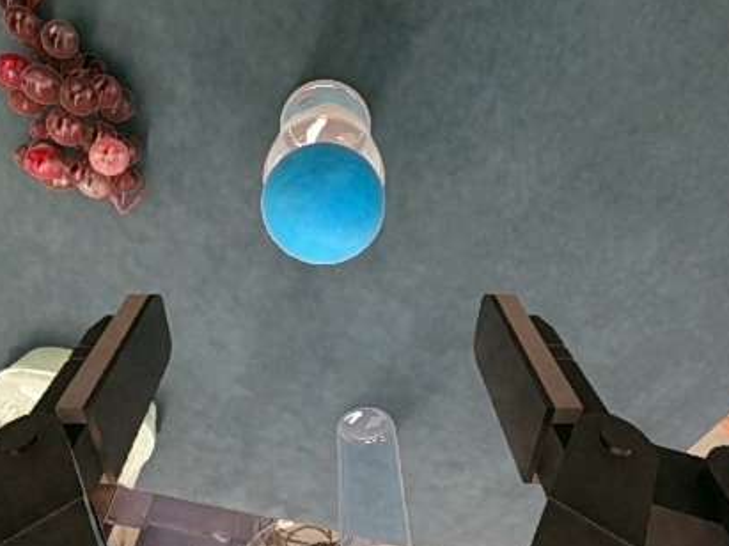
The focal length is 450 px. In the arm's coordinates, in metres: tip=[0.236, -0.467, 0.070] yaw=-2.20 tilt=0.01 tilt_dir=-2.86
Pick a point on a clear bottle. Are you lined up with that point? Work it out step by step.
Clear bottle: at (384, 523)
Where the gripper would land: (323, 227)
Error right in the picture ≈ 0.043 m
Error up in the picture ≈ -0.274 m
Picture right, in the arm's axes = (cos(yaw), sin(yaw)) = (cos(-2.20), sin(-2.20)) = (-0.589, -0.808)
Picture up, in the arm's axes = (-sin(yaw), cos(yaw)) = (0.808, -0.589)
Move = error right × picture right + error up × picture up = 0.043 × (-0.589, -0.808) + (-0.274) × (0.808, -0.589) = (-0.247, 0.127) m
New position = tip + move = (0.236, -0.467) + (-0.247, 0.127) = (-0.011, -0.340) m
Length of the move = √((-0.247)² + 0.127²) = 0.278 m
Lined up (within 0.02 m)? 0.278 ≥ 0.02, so no
